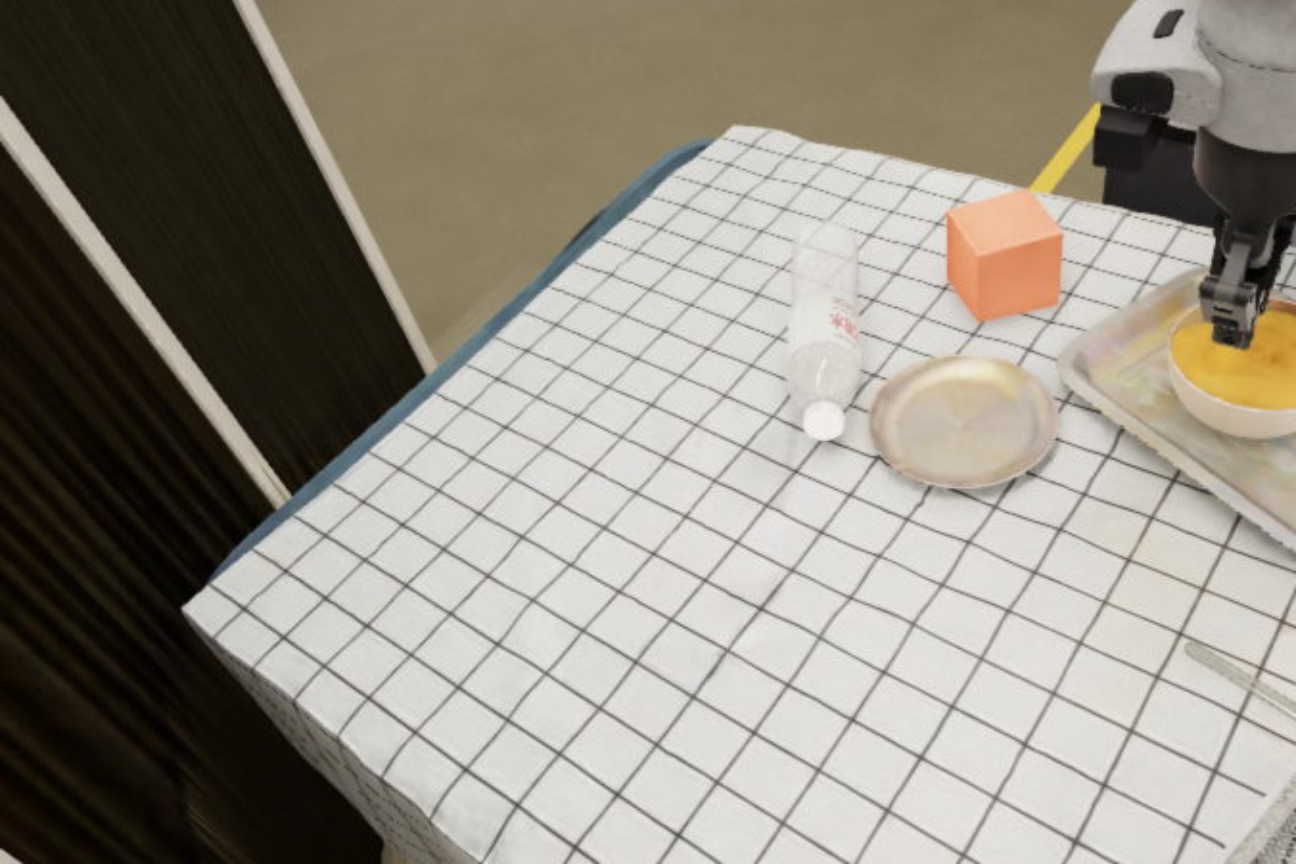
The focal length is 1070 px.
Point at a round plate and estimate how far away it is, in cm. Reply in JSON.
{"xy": [953, 435], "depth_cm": 78.5}
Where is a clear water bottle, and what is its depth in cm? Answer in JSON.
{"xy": [834, 347], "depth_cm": 79.4}
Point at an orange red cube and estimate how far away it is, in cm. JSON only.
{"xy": [990, 280], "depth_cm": 83.4}
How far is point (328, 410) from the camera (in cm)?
122.5
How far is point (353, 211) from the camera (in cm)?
125.1
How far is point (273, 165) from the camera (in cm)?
111.9
